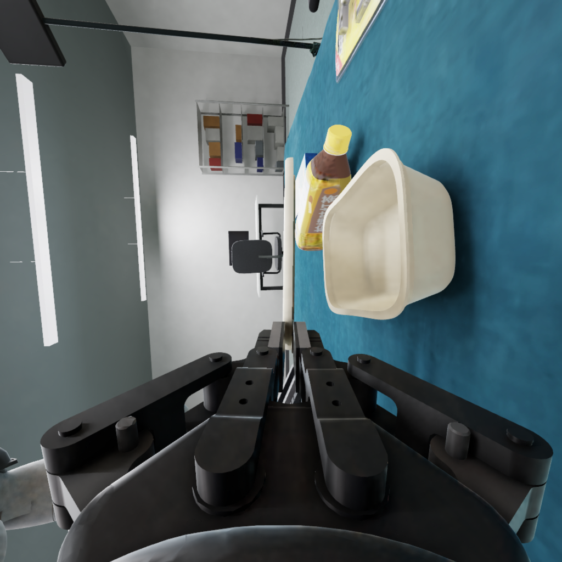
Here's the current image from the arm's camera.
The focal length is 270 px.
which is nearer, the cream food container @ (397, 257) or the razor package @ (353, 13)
The cream food container is nearer the lens.
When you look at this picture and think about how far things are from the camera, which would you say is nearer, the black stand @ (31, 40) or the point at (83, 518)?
The point at (83, 518), I think.
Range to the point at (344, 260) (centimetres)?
I'd say 34.7 centimeters.
